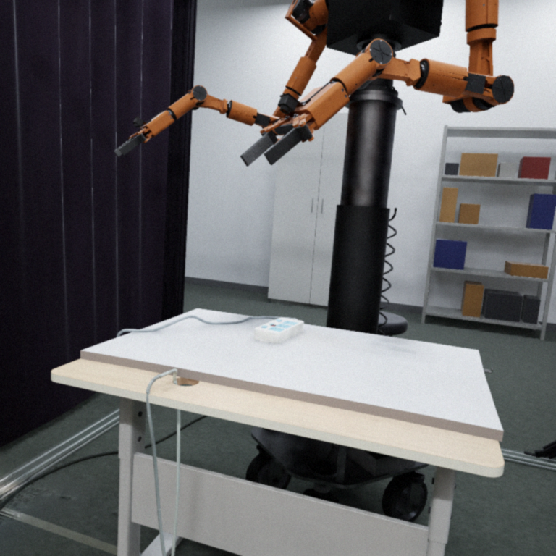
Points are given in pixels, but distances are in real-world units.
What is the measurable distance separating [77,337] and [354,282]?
1355 millimetres

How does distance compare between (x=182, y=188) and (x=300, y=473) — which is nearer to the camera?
(x=300, y=473)

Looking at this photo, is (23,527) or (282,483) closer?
(23,527)

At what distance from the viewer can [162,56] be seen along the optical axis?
2.570 m

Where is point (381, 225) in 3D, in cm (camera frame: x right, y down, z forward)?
(29.4, -14.9, 135.9)

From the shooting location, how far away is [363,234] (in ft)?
4.425

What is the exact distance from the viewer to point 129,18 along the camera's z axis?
2.331m

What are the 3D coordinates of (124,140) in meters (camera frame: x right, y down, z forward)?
(-0.769, -0.692, 2.397)

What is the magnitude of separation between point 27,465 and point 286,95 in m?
1.551

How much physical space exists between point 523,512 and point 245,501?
1133 mm

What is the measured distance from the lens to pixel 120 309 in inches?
96.74

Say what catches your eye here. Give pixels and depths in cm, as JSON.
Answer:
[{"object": "white power strip", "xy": [281, 326], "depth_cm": 118.6}, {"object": "cord", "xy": [153, 444], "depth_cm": 84.6}]

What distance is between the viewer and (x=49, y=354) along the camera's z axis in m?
1.924

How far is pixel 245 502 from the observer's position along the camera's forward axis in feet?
3.325

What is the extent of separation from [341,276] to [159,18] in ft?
6.459

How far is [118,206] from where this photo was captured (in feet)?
7.833

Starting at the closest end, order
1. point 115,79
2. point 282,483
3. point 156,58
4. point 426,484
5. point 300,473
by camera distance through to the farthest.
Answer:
1. point 300,473
2. point 282,483
3. point 426,484
4. point 115,79
5. point 156,58

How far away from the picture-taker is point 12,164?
1.659 m
